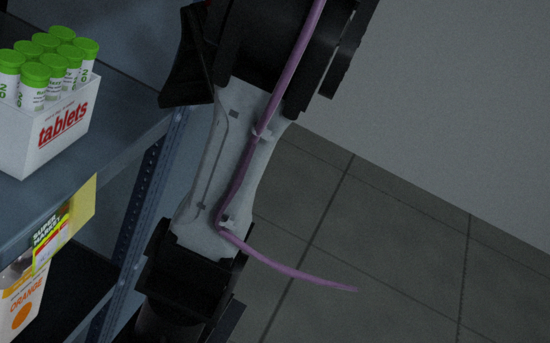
Input: Find the distance between the green-capped tablet tube at x=29, y=101 and the camera.
Output: It's 71 cm away.
Input: Verify: the surface at x=347, y=235 has smaller depth from the camera than the price tag at x=71, y=223.
Output: No.
Input: Looking at this photo, is the surface at x=456, y=282 or the surface at x=282, y=282 farther from where the picture was taken?
Output: I'd go with the surface at x=456, y=282.
Input: I'm trying to figure out if the surface at x=285, y=216 or the surface at x=305, y=104 is closer to the camera. Which?
Output: I'd say the surface at x=305, y=104.
